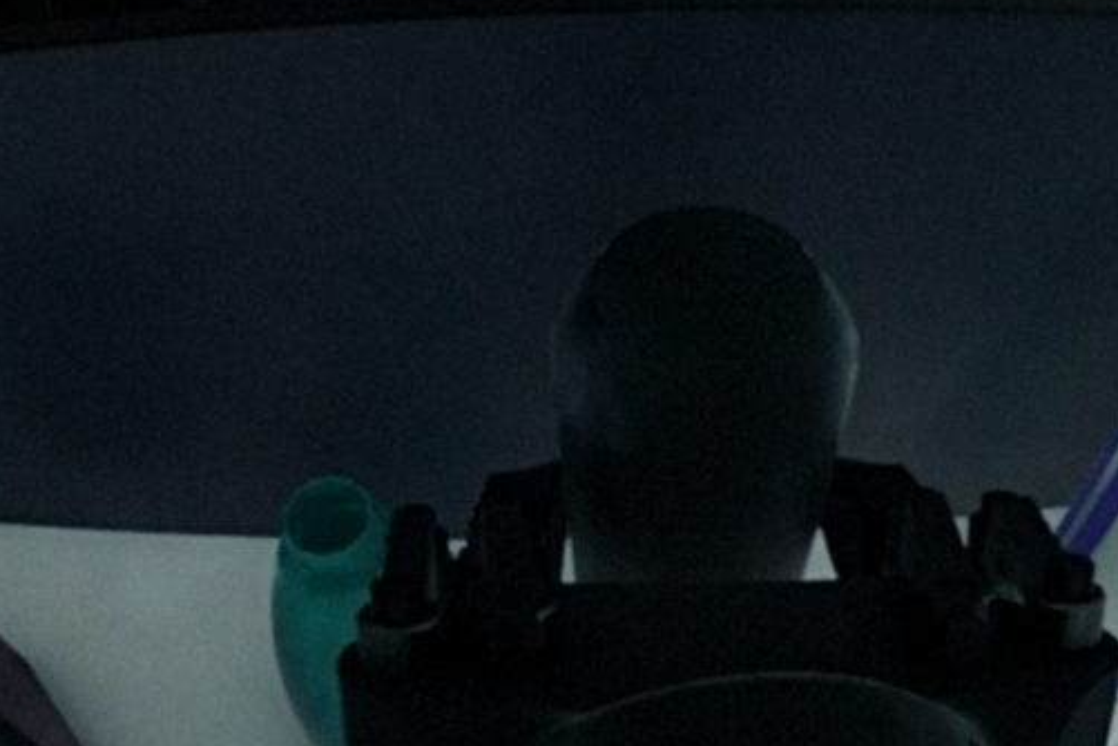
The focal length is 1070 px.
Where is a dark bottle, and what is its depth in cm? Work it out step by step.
Pixel: (699, 474)
Opposite edges: (553, 394), (851, 394)
Apparent size = 851 - 553 = 298 px
Actual size ≈ 4.8 cm
Depth = focal length × actual size / apparent size = 1070 × 4.8 / 298 = 17.2 cm
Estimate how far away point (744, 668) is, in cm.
11.2
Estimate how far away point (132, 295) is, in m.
0.299
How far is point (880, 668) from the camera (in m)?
0.111
